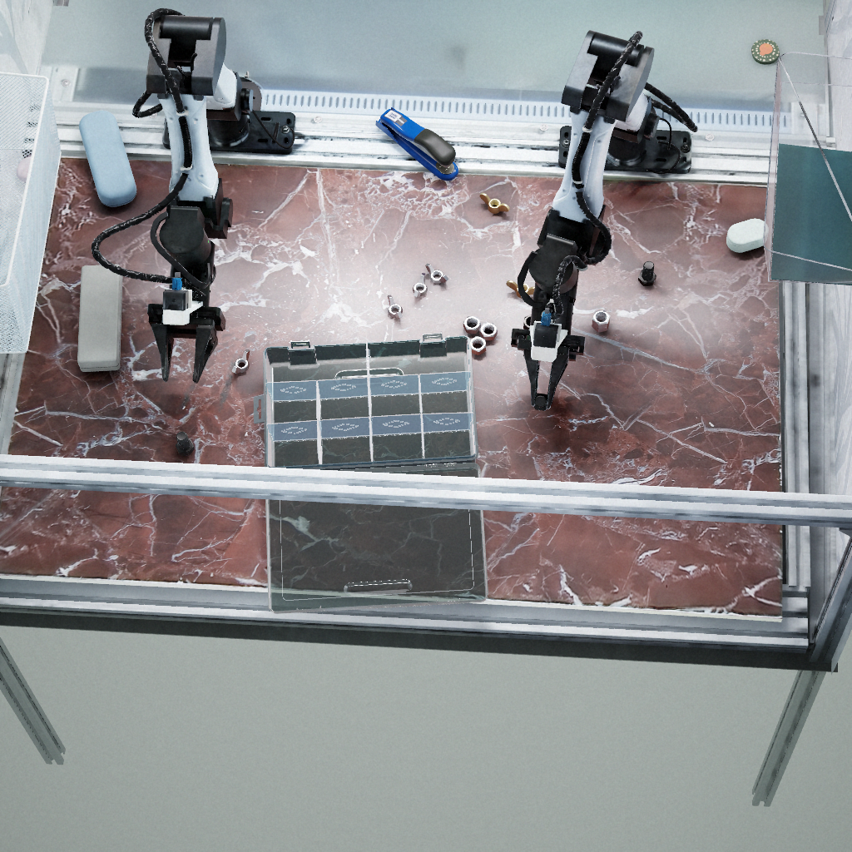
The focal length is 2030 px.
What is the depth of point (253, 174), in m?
3.106
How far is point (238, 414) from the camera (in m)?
2.916
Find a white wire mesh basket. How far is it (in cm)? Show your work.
Position in the image: (35, 215)
Edge pixels: (30, 74), (30, 334)
Apparent size = 334 - 74 = 260 px
True size ≈ 35.3 cm
Depth = focal length · true size / apparent size = 2030 · 35.3 / 260 = 275.6 cm
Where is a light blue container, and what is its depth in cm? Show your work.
Position in the image: (112, 150)
Edge pixels: (89, 164), (126, 153)
Apparent size = √((126 - 89)² + (164 - 153)²) = 39 px
True size ≈ 5.9 cm
Depth = focal length · true size / apparent size = 2030 · 5.9 / 39 = 307.1 cm
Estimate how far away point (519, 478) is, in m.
2.857
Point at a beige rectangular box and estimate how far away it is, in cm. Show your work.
Position in the image: (104, 287)
Edge pixels: (79, 318), (121, 319)
Apparent size = √((121 - 79)² + (319 - 318)²) = 42 px
True size ≈ 6.1 cm
Depth = focal length · true size / apparent size = 2030 · 6.1 / 42 = 294.8 cm
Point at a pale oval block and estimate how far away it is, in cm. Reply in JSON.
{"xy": [750, 237], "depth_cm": 299.7}
